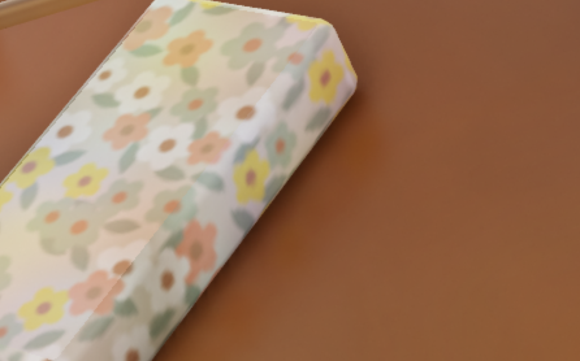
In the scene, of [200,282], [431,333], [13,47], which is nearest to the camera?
[431,333]

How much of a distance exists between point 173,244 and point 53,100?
95mm

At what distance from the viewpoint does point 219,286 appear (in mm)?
480

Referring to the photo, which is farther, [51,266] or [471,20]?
[471,20]

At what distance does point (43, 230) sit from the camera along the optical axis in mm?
481

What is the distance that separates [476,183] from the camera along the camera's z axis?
0.473 meters

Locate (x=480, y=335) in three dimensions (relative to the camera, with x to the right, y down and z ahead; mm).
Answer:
(37, 30, 442)

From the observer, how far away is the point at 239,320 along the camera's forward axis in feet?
1.543

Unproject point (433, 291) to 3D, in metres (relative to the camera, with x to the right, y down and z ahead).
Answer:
(0.029, 0.022, 0.455)

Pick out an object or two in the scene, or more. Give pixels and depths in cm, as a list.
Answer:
- small floral box (152, 169): 48.2 cm

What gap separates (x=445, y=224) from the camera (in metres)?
0.468

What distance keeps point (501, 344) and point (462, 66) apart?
0.086m

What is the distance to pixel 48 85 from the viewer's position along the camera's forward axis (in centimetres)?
55.5

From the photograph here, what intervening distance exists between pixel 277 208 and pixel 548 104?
63 mm

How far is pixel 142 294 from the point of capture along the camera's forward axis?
463 mm

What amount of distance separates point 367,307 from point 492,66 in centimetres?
7.0

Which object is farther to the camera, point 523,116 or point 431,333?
point 523,116

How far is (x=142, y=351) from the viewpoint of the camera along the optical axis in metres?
0.466
